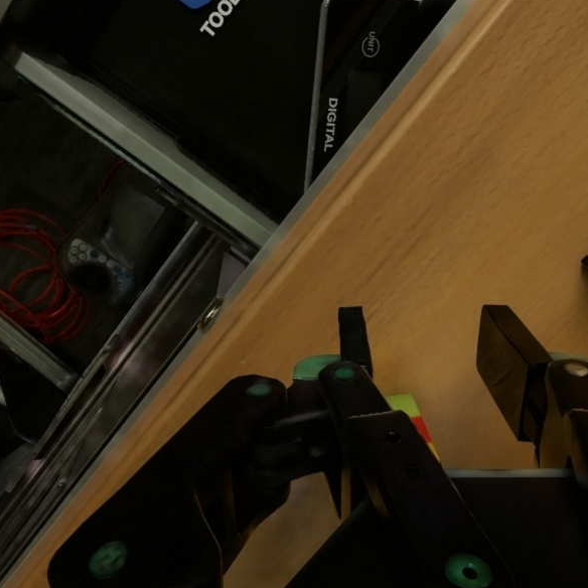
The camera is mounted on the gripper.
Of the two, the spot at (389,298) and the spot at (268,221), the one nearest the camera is the spot at (389,298).
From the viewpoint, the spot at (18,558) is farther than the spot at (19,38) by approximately 8.7 cm.
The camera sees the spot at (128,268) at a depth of 115.0 cm.
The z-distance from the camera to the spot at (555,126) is 23.0 cm.
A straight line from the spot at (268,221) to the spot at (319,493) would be 16.7 cm long.
